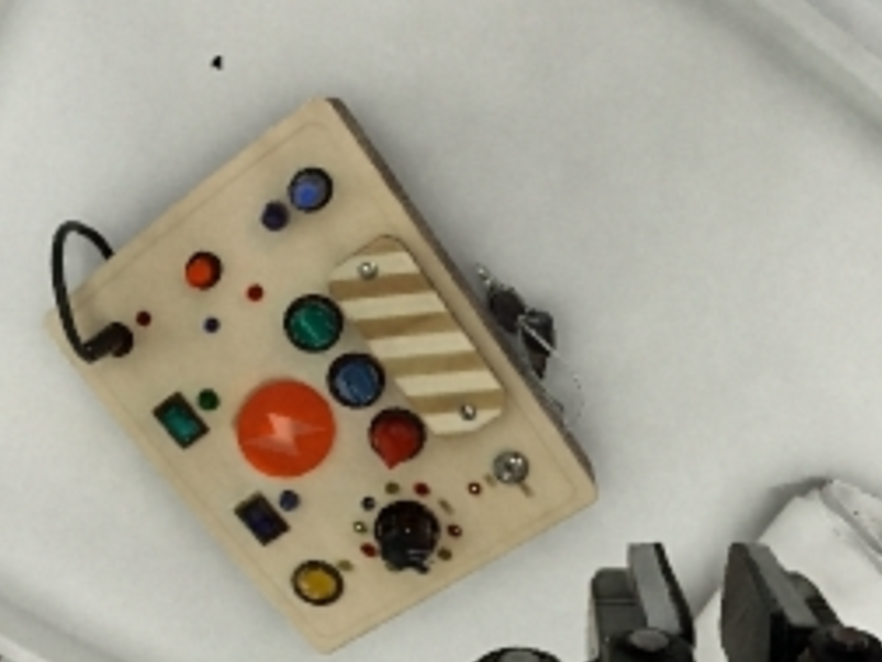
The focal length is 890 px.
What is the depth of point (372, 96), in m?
0.325
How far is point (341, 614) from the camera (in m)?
0.386
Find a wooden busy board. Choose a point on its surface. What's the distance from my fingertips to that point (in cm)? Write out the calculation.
Where the fingertips would meet: pixel (689, 591), depth ~ 16.7 cm
Wooden busy board: pixel (288, 418), depth ~ 34.7 cm
Forward = object depth - fingertip depth = 34.7 - 16.7 = 18.0 cm
Right of the fingertips ~ -12.5 cm
Down from the fingertips ~ -4.2 cm
Straight-line distance = sqrt(forward**2 + right**2 + down**2) = sqrt(18.0**2 + (-12.5)**2 + (-4.2)**2) = 22.3 cm
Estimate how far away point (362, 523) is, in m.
0.367
